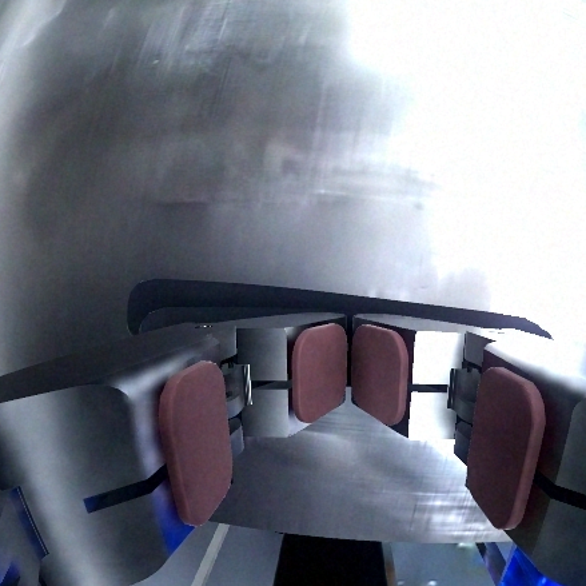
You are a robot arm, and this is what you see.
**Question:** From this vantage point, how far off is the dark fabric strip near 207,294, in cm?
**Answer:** 15.6 centimeters

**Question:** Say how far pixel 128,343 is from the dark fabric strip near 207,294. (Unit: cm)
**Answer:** 8.1 centimeters

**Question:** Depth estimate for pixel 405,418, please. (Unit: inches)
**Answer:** 3.9 inches

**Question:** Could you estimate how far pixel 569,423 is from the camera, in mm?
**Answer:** 39 millimeters

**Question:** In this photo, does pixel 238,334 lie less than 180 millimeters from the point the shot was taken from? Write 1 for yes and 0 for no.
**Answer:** 1

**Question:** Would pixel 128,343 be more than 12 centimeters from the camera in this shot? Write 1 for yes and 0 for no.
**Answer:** 0

